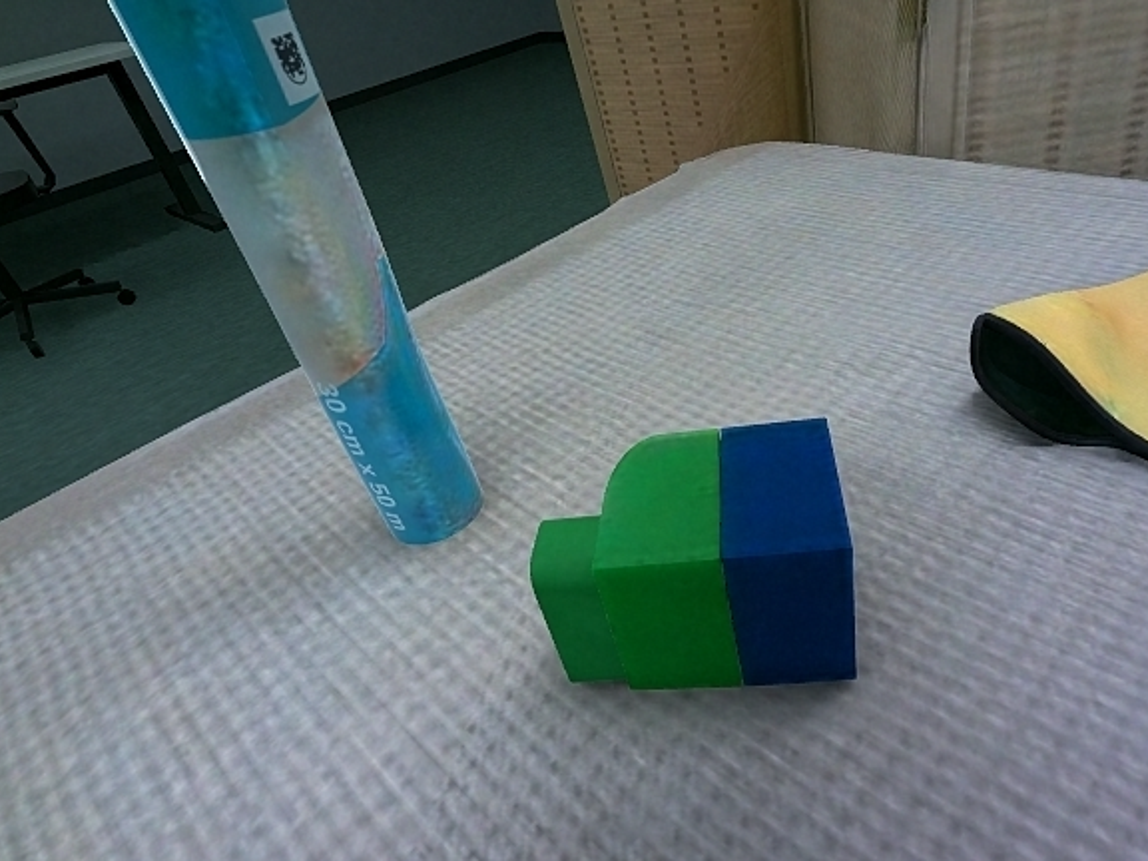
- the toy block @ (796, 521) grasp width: 4 cm.
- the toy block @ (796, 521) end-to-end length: 9 cm.
